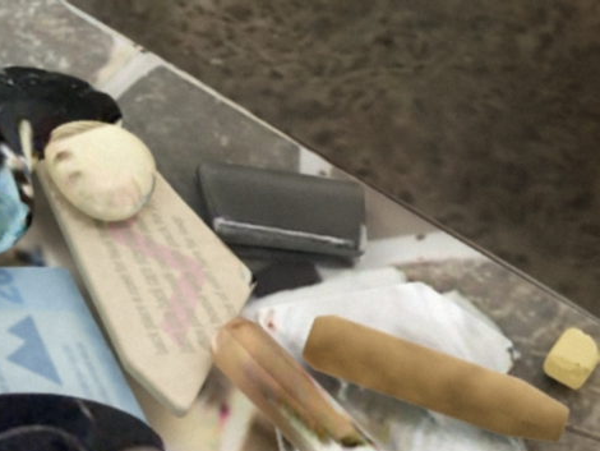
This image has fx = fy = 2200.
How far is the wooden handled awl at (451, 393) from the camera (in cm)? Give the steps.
Actual size ≈ 2.1 cm
Edge pixels: (444, 415), (463, 359)
Size in the image = √((463 − 444)² + (415 − 359)²) = 59 px
Distance from the camera = focal length × actual size ÷ size in the image = 2200 × 2.1 ÷ 59 = 78.3 cm
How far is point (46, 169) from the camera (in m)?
0.82
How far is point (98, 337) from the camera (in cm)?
79.5
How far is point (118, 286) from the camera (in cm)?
79.3
